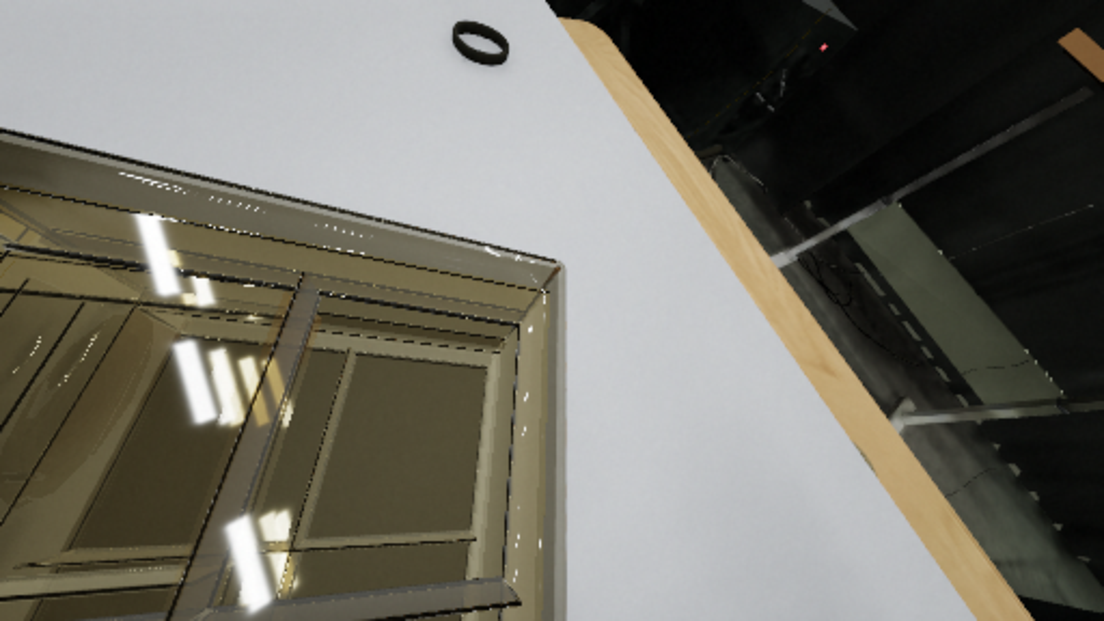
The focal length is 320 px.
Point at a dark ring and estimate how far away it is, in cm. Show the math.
Position in the image: (481, 57)
Opposite edges: (453, 34), (508, 53)
Apparent span = sqrt((508 - 453)^2 + (53 - 34)^2) = 58 px
True span ≈ 4.5 cm
Distance = focal length * true span / apparent span = 320 * 4.5 / 58 = 24.8 cm
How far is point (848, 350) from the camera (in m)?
1.288
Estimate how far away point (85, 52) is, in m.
0.164
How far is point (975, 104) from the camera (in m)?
1.140
